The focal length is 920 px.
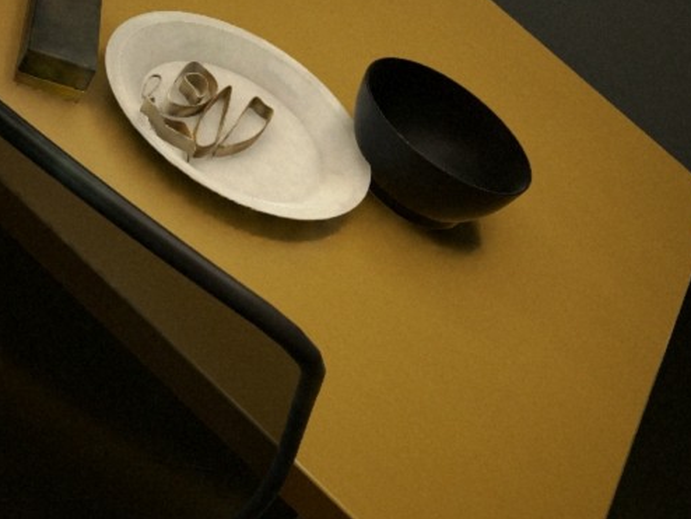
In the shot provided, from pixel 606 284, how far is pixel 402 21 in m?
0.393

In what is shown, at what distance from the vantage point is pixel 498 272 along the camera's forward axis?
0.814 metres

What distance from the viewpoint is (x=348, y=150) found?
0.772 metres

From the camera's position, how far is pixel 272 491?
0.496 meters

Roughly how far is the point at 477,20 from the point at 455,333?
633 mm

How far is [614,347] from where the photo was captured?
2.746 feet

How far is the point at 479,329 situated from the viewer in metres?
0.737

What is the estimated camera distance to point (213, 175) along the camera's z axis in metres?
0.676

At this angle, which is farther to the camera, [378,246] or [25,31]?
[378,246]

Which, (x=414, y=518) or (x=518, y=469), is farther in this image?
(x=518, y=469)

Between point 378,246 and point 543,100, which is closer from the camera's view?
point 378,246

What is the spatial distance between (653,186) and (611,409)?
47.9 centimetres

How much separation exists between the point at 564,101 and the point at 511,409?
2.013 feet

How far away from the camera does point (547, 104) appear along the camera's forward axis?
1.153 metres

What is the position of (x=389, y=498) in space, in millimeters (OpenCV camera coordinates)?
(27, 146, 560)

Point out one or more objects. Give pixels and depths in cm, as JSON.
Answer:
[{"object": "curled brown strips", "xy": [199, 153], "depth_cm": 67.3}, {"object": "curled brown strip", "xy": [199, 67], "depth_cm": 74.5}, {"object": "black bowl", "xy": [416, 123], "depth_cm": 86.8}]

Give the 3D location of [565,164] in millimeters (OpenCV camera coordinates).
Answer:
(251, -108, 1057)

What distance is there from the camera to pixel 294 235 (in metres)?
0.685
